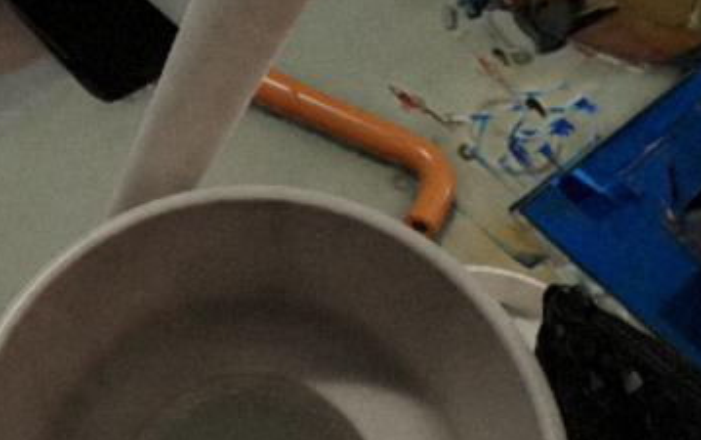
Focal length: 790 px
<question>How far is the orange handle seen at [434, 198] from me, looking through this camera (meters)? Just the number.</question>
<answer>0.505</answer>
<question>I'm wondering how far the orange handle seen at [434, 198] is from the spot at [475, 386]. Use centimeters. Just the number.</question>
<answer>39.6</answer>
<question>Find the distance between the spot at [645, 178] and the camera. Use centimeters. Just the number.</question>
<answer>54.7</answer>
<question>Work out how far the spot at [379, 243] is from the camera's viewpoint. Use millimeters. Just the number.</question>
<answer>109</answer>
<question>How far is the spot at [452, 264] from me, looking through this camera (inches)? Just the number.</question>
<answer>4.1</answer>
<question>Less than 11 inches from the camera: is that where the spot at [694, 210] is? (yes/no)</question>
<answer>no</answer>
